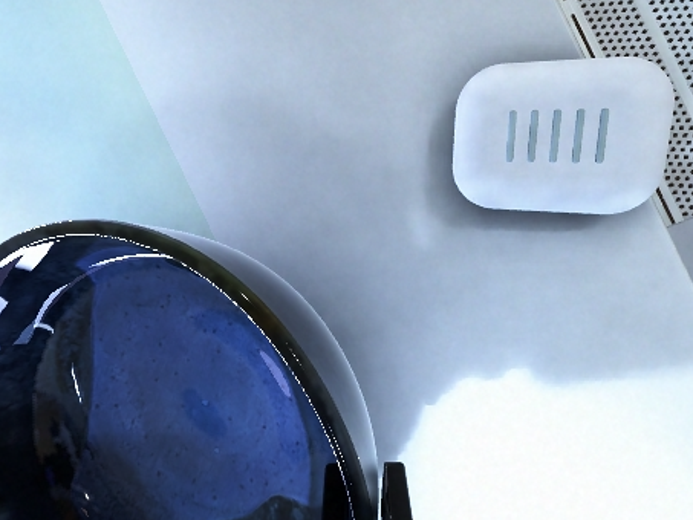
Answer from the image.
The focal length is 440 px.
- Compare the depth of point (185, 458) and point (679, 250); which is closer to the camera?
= point (185, 458)
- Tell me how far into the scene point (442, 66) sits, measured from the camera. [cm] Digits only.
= 15.3
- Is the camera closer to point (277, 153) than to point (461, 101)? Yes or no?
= No
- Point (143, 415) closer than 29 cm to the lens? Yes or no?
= Yes
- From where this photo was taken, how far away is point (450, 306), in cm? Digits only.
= 17.0
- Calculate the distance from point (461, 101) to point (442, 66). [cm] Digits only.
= 2.5
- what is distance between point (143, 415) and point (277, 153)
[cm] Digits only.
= 14.6
